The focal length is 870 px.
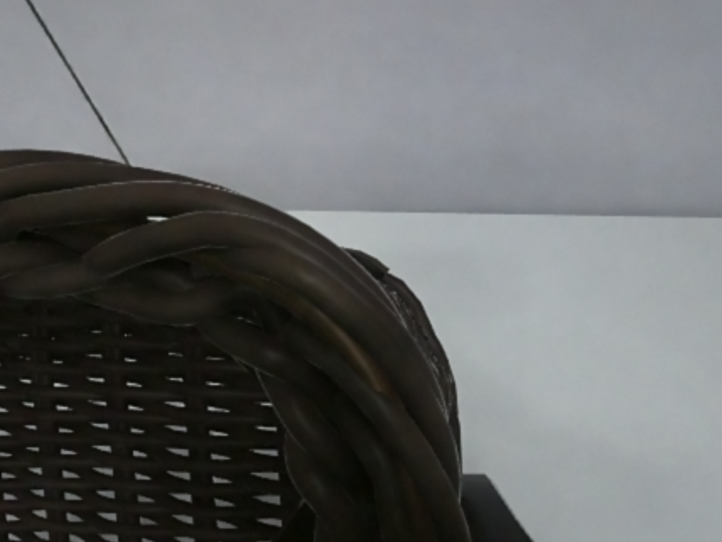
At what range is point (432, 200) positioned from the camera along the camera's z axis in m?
0.425

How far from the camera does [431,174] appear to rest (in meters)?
0.414

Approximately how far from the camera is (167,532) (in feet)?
0.677

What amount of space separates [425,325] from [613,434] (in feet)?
0.467

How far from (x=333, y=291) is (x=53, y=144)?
1.534 ft

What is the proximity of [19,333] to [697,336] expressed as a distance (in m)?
0.229

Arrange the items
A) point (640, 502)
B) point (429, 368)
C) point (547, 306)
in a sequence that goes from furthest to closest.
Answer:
point (547, 306) → point (640, 502) → point (429, 368)

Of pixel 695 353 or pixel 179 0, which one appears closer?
pixel 695 353

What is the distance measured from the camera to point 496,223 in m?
0.396

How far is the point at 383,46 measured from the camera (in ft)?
1.223

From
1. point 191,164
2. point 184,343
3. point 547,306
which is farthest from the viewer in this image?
point 191,164

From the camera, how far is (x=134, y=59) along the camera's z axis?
43.5 centimetres

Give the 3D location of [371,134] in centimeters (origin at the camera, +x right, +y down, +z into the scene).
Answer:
(0.5, -6.3, 41.0)

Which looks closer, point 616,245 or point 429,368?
point 429,368

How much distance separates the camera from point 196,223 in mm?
82

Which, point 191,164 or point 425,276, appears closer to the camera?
point 425,276

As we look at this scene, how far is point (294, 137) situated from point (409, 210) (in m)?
0.066

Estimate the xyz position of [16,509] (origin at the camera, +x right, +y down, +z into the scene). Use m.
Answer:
(-0.088, 0.061, 0.222)

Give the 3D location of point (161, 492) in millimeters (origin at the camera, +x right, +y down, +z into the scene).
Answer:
(-47, 52, 205)

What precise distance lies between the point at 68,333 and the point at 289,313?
141mm

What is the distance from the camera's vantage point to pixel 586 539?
271 millimetres

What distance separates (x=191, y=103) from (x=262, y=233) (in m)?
0.377

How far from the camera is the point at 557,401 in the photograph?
0.314 meters
